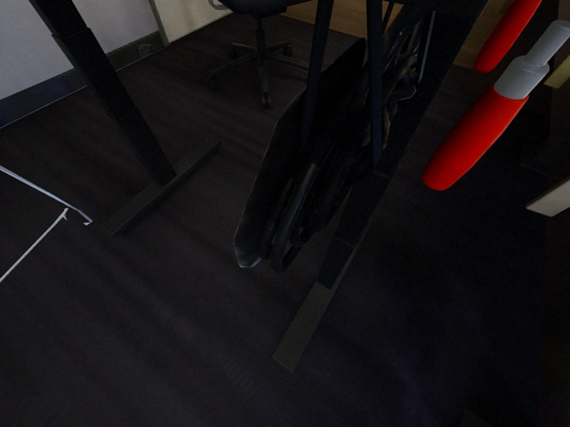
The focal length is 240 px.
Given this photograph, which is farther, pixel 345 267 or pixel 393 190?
pixel 393 190

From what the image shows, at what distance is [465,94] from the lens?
4.976 feet

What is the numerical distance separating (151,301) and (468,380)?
3.410ft

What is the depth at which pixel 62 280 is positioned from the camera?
0.874 metres

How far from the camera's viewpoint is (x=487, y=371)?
0.735 metres

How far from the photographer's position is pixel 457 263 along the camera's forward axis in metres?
0.919

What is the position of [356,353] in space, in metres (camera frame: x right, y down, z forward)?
(0.225, 0.441, 0.758)

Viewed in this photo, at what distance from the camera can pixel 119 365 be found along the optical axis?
0.737 m

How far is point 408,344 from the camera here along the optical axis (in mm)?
772

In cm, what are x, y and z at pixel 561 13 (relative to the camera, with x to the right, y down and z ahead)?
(42.5, -30.7, 37.0)

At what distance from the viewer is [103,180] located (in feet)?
3.691

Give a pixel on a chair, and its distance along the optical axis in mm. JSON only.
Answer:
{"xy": [271, 6], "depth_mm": 1073}

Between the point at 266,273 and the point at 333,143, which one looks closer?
the point at 333,143

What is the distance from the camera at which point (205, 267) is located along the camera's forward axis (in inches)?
35.61

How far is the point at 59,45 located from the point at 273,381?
1053 millimetres

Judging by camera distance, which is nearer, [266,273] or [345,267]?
[345,267]

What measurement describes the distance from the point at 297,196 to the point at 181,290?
34.08 inches

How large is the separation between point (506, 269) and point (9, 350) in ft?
5.651
